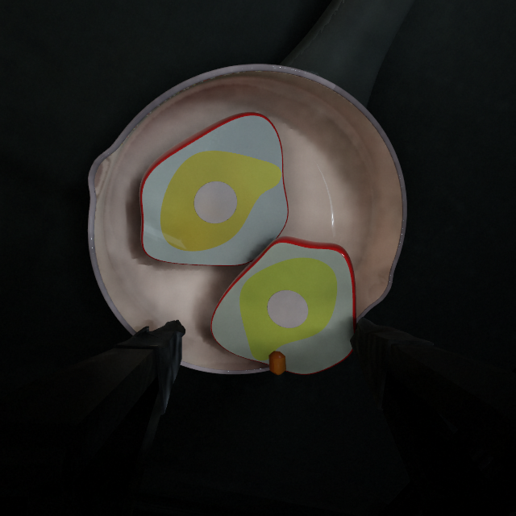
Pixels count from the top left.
Approach-axis distance from fingertips to the point at (29, 100), please.
31 mm

From where the fingers are now, what move reaches the point at (168, 506)? Give all three directions.
left by 56 mm; down by 150 mm; forward by 34 mm

Need depth of the point at (123, 301) from the camera.
153 mm

